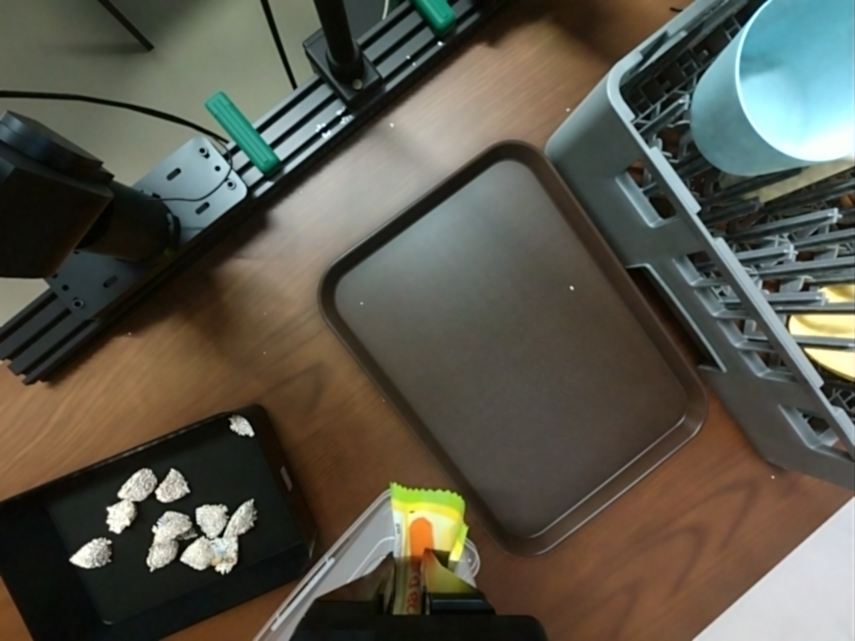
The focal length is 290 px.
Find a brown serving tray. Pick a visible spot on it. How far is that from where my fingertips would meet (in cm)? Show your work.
Where the fingertips would meet: at (410, 560), depth ≈ 15.5 cm
Brown serving tray: at (522, 352), depth ≈ 33.3 cm
Forward = object depth - fingertip depth = 33.3 - 15.5 = 17.8 cm
Right of the fingertips ≈ 12.0 cm
Down from the fingertips ≈ -9.3 cm
Distance = √(forward² + right² + down²) = √(17.8² + 12.0² + (-9.3)²) = 23.4 cm
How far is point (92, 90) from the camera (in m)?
0.991
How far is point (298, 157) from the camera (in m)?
0.296
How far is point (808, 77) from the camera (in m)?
0.230
